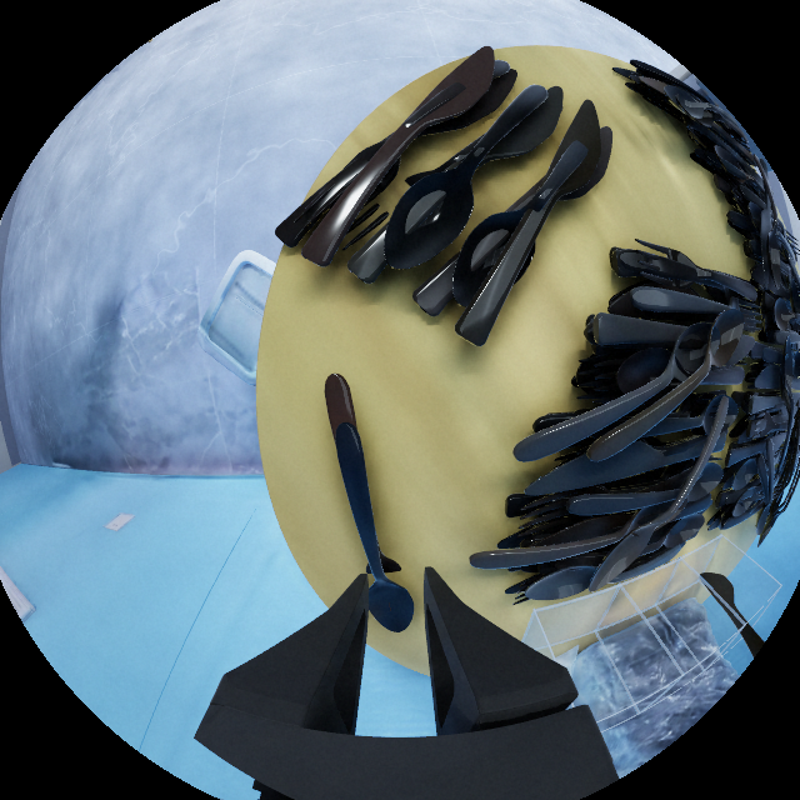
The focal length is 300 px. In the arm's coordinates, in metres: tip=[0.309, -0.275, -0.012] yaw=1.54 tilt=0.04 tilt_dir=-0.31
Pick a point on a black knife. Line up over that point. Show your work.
Black knife: pixel (285, 230)
Going straight down, the gripper lands at: (397, 527)
Gap right in the image ≈ -0.047 m
Gap up in the image ≈ 0.142 m
Image right, in the arm's axes = (cos(yaw), sin(yaw)) = (cos(1.54), sin(1.54)) = (0.031, 1.000)
Image up, in the arm's axes = (-sin(yaw), cos(yaw)) = (-1.000, 0.031)
Move = gap right × image right + gap up × image up = -0.047 × (0.031, 1.000) + 0.142 × (-1.000, 0.031) = (-0.143, -0.043) m
Goal = tip + move = (0.309, -0.275) + (-0.143, -0.043) = (0.166, -0.318) m
Distance to move = √((-0.143)² + (-0.043)²) = 0.149 m
Lined up before the move (within 0.02 m)? 0.149 ≥ 0.02, so no
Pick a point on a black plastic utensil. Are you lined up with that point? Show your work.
Black plastic utensil: pixel (519, 245)
Going straight down, the gripper lands at: (397, 527)
Gap right in the image ≈ 0.049 m
Gap up in the image ≈ 0.132 m
Image right, in the arm's axes = (cos(yaw), sin(yaw)) = (cos(1.54), sin(1.54)) = (0.031, 1.000)
Image up, in the arm's axes = (-sin(yaw), cos(yaw)) = (-1.000, 0.031)
Move = gap right × image right + gap up × image up = 0.049 × (0.031, 1.000) + 0.132 × (-1.000, 0.031) = (-0.130, 0.053) m
Goal = tip + move = (0.309, -0.275) + (-0.130, 0.053) = (0.179, -0.222) m
Distance to move = √((-0.130)² + 0.053²) = 0.140 m
Lined up (within 0.02 m)? 0.140 ≥ 0.02, so no
